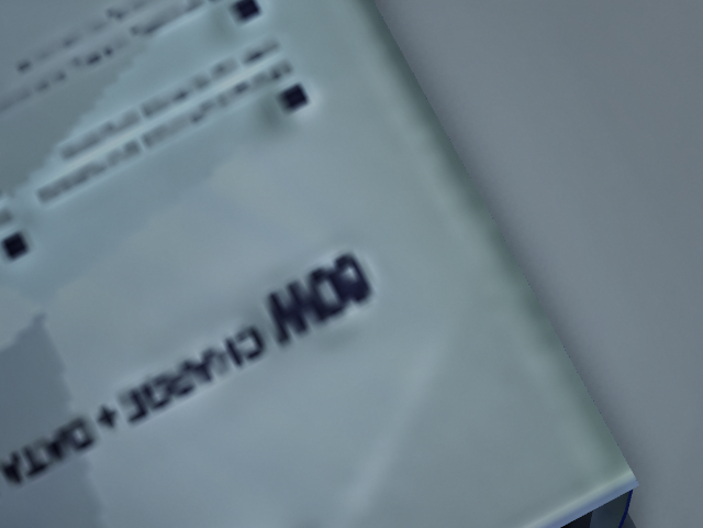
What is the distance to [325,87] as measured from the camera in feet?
0.418

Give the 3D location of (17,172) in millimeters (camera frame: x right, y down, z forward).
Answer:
(-44, -12, 128)

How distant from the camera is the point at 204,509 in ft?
0.405

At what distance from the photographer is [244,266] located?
0.413 ft

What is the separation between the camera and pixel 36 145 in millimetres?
128

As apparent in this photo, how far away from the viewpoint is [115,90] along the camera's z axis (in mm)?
128

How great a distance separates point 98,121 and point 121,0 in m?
0.016

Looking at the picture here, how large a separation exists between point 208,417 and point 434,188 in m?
0.041

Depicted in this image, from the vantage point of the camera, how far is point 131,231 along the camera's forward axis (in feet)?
0.416

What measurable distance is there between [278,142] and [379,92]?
1.5 centimetres

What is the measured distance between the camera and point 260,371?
0.125 metres

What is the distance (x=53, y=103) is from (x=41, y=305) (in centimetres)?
2.6

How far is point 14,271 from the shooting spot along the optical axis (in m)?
0.127

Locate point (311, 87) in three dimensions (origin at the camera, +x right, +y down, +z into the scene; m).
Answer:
(-0.005, -0.023, 0.128)

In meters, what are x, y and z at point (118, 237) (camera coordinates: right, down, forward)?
(-0.030, -0.003, 0.127)

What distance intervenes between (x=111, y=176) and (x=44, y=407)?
0.101ft

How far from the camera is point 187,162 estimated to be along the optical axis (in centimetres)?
12.7

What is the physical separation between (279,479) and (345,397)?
13 mm
